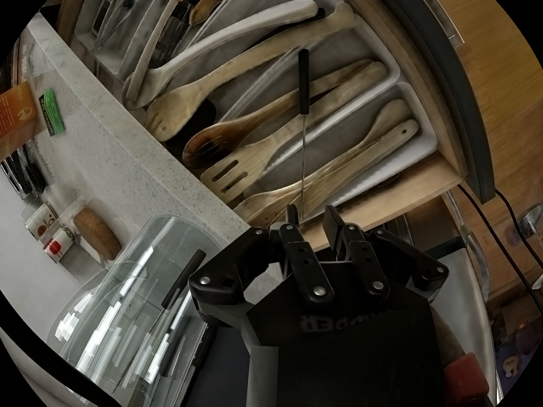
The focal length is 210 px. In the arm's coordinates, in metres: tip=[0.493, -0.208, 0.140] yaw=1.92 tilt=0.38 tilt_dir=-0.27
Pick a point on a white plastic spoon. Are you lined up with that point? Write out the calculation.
White plastic spoon: pixel (282, 10)
Where the gripper would land: (318, 145)
Gap right in the picture ≈ -0.047 m
Gap up in the picture ≈ 0.170 m
Picture right, in the arm's axes = (cos(yaw), sin(yaw)) = (cos(1.92), sin(1.92)) = (-0.342, 0.940)
Picture up, in the arm's axes = (-sin(yaw), cos(yaw)) = (-0.940, -0.342)
Move = gap right * picture right + gap up * picture up = -0.047 * (-0.342, 0.940) + 0.170 * (-0.940, -0.342) = (-0.144, -0.102) m
New position = tip + move = (0.493, -0.208) + (-0.144, -0.102) = (0.349, -0.310) m
Length of the move = sqrt((-0.144)^2 + (-0.102)^2) = 0.176 m
Lined up (within 0.02 m)? 0.176 >= 0.02, so no
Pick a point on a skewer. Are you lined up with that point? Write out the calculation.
Skewer: pixel (306, 76)
Where the gripper would land: (318, 145)
Gap right in the picture ≈ -0.023 m
Gap up in the picture ≈ 0.099 m
Picture right, in the arm's axes = (cos(yaw), sin(yaw)) = (cos(1.92), sin(1.92)) = (-0.342, 0.940)
Picture up, in the arm's axes = (-sin(yaw), cos(yaw)) = (-0.940, -0.342)
Move = gap right * picture right + gap up * picture up = -0.023 * (-0.342, 0.940) + 0.099 * (-0.940, -0.342) = (-0.085, -0.055) m
New position = tip + move = (0.493, -0.208) + (-0.085, -0.055) = (0.408, -0.263) m
Length of the move = sqrt((-0.085)^2 + (-0.055)^2) = 0.101 m
Lined up (within 0.02 m)? 0.101 >= 0.02, so no
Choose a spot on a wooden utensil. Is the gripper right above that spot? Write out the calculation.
Wooden utensil: pixel (250, 162)
Where the gripper would land: (318, 145)
Gap right in the picture ≈ -0.088 m
Gap up in the picture ≈ -0.020 m
Picture right, in the arm's axes = (cos(yaw), sin(yaw)) = (cos(1.92), sin(1.92)) = (-0.342, 0.940)
Picture up, in the arm's axes = (-sin(yaw), cos(yaw)) = (-0.940, -0.342)
Move = gap right * picture right + gap up * picture up = -0.088 * (-0.342, 0.940) + (-0.020) * (-0.940, -0.342) = (0.049, -0.076) m
New position = tip + move = (0.493, -0.208) + (0.049, -0.076) = (0.542, -0.284) m
Length of the move = sqrt(0.049^2 + (-0.076)^2) = 0.090 m
Lined up (within 0.02 m)? 0.090 >= 0.02, so no
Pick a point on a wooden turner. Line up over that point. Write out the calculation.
Wooden turner: pixel (365, 159)
Where the gripper would land: (318, 145)
Gap right in the picture ≈ 0.063 m
Gap up in the picture ≈ 0.006 m, after correcting for the viewing angle (in raw pixels, the point is below the landing spot)
Picture right, in the arm's axes = (cos(yaw), sin(yaw)) = (cos(1.92), sin(1.92)) = (-0.342, 0.940)
Picture up, in the arm's axes = (-sin(yaw), cos(yaw)) = (-0.940, -0.342)
Move = gap right * picture right + gap up * picture up = 0.063 * (-0.342, 0.940) + 0.006 * (-0.940, -0.342) = (-0.027, 0.057) m
New position = tip + move = (0.493, -0.208) + (-0.027, 0.057) = (0.466, -0.151) m
Length of the move = sqrt((-0.027)^2 + 0.057^2) = 0.063 m
Already lined up (within 0.02 m)? 0.063 >= 0.02, so no
